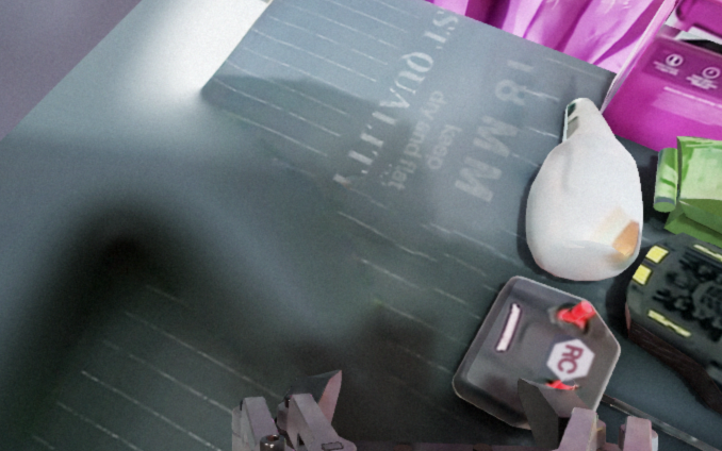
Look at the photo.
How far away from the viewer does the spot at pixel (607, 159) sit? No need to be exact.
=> 31 cm.
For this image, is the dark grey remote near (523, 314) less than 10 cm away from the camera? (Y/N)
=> N.
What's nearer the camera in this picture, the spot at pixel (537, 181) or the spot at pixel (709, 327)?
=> The spot at pixel (709, 327).
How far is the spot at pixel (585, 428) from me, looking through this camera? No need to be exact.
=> 13 cm.
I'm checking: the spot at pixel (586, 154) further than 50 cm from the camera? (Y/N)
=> N.
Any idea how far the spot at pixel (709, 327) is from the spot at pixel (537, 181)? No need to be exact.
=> 13 cm.
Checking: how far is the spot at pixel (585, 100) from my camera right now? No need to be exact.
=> 39 cm.
